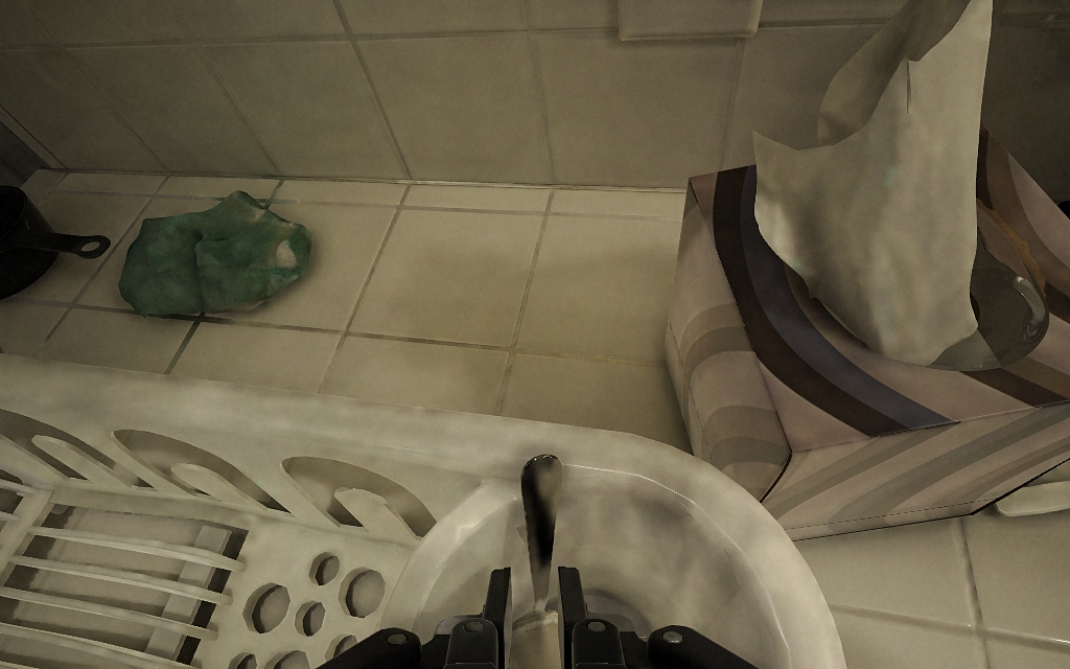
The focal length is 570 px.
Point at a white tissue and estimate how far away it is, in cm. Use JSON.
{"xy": [905, 184], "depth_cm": 13.4}
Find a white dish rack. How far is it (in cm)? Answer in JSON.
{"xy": [620, 525], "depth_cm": 19.3}
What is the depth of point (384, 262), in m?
0.391
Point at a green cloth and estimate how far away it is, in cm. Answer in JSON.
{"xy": [223, 267], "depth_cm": 38.5}
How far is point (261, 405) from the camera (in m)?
0.204
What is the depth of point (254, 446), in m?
0.208
